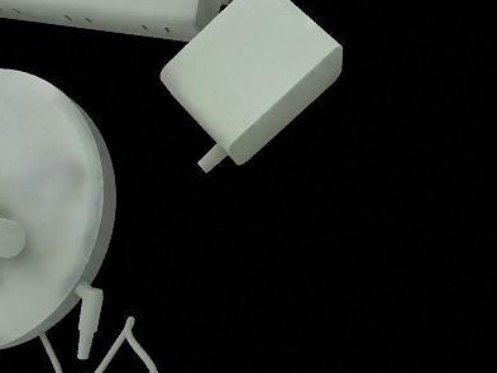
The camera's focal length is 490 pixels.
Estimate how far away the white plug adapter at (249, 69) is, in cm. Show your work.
True size ~ 6.5 cm
Edge pixels: (197, 122), (305, 14)
Size in pixels = sqrt((305 - 197)**2 + (122 - 14)**2) = 153 px
Distance from the camera = focal length * true size / size in pixels = 490 * 6.5 / 153 = 20.8 cm
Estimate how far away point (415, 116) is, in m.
0.219
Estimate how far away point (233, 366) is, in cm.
22.4
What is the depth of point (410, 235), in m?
0.213
